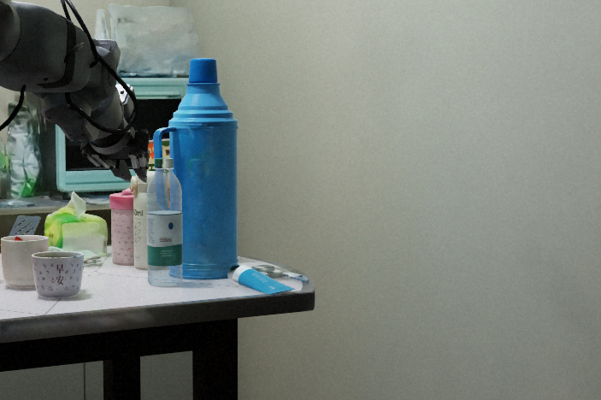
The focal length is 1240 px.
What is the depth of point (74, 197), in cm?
243.5
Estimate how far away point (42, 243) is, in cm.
206.8
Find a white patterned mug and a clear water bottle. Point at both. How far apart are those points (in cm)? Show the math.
White patterned mug: pixel (63, 279), depth ~ 196.3 cm
Clear water bottle: pixel (169, 255), depth ~ 207.4 cm
Difference across the image ~ 16.7 cm
Depth difference = 207.4 - 196.3 = 11.1 cm
Straight-line distance = sqrt(difference across the image**2 + depth difference**2) = sqrt(16.7**2 + 11.1**2) = 20.1 cm
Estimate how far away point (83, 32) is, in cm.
137.3
